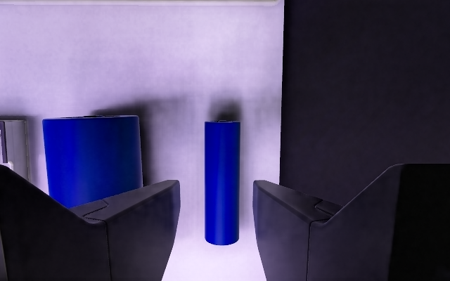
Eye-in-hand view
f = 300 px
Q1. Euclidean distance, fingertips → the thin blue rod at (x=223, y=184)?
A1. 0.5 in

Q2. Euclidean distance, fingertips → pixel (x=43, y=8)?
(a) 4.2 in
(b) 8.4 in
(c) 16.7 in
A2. (a) 4.2 in

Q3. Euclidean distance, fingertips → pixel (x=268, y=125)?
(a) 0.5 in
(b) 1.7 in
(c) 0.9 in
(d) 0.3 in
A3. (b) 1.7 in

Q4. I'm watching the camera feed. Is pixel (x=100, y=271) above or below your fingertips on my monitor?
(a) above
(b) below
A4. (b) below

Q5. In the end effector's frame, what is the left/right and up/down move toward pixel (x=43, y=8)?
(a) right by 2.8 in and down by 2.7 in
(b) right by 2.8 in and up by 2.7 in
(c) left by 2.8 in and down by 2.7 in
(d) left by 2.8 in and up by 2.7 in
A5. (d) left by 2.8 in and up by 2.7 in

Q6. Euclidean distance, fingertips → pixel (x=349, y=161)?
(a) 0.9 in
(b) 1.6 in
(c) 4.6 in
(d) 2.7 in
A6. (d) 2.7 in

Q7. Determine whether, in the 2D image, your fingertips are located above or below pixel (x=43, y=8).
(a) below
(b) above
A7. (a) below

